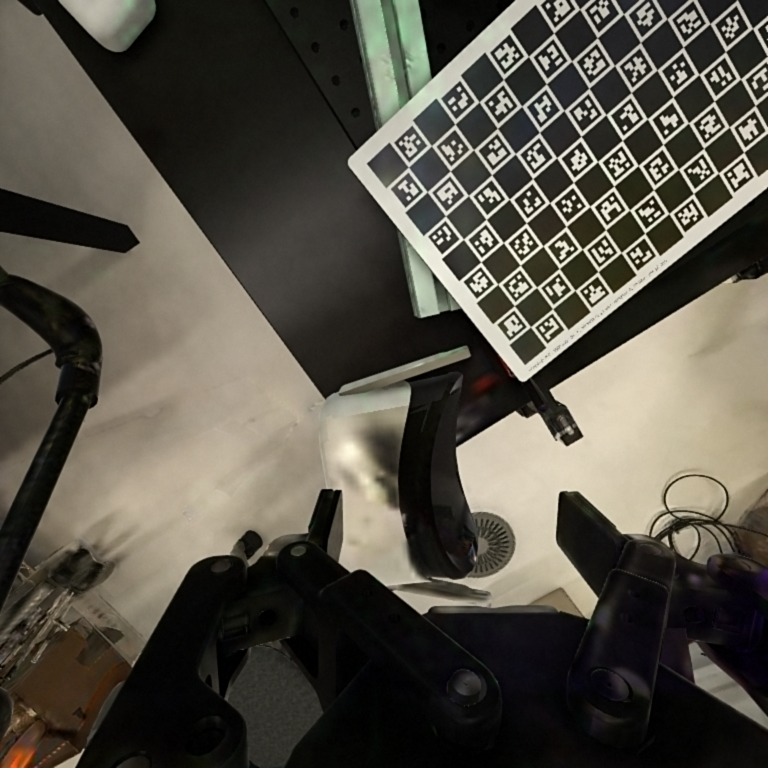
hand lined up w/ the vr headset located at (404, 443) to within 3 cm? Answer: Yep
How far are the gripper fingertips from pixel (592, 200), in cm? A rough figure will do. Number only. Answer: 24
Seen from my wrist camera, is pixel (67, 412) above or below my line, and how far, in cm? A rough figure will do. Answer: 2 up
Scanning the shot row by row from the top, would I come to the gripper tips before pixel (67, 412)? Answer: Nope
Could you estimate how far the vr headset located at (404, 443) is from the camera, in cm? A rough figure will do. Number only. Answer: 28
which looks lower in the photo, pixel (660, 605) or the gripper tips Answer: Pixel (660, 605)
